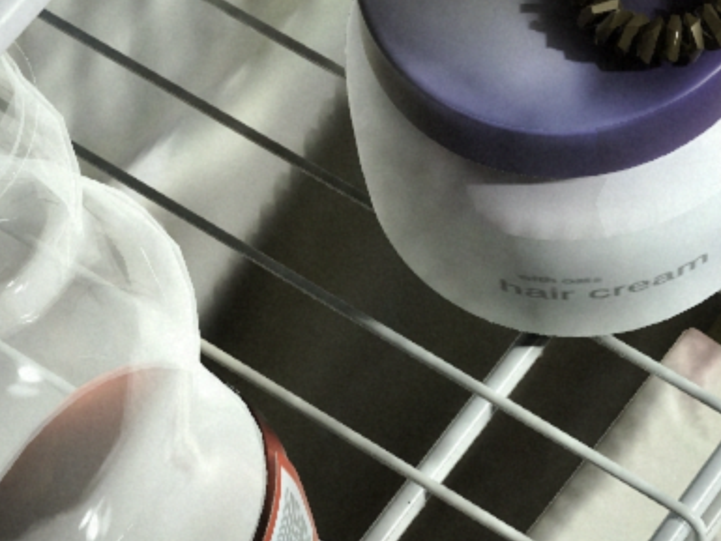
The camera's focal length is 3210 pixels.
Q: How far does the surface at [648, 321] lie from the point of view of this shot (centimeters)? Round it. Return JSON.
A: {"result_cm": 70}
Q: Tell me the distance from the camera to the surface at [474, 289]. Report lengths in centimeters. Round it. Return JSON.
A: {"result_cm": 70}
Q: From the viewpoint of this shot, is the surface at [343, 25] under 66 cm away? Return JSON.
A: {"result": false}
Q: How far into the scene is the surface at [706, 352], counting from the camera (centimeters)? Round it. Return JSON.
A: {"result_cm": 97}
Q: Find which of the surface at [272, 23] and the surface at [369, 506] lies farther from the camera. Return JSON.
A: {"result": "surface at [369, 506]"}
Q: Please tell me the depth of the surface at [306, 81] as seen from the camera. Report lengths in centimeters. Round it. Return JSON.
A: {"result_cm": 125}
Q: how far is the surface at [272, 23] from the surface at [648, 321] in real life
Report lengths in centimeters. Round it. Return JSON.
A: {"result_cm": 51}
